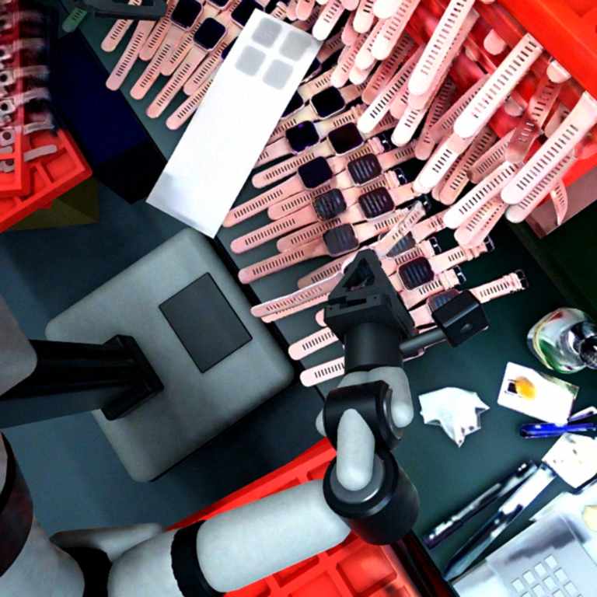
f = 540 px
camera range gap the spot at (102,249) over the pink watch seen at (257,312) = 925 millimetres.
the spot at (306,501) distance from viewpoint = 428 millimetres.
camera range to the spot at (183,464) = 1471 millimetres.
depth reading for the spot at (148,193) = 1552 millimetres.
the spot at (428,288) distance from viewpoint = 700 millimetres.
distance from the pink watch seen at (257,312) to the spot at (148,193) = 1047 millimetres.
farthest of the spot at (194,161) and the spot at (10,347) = The spot at (194,161).
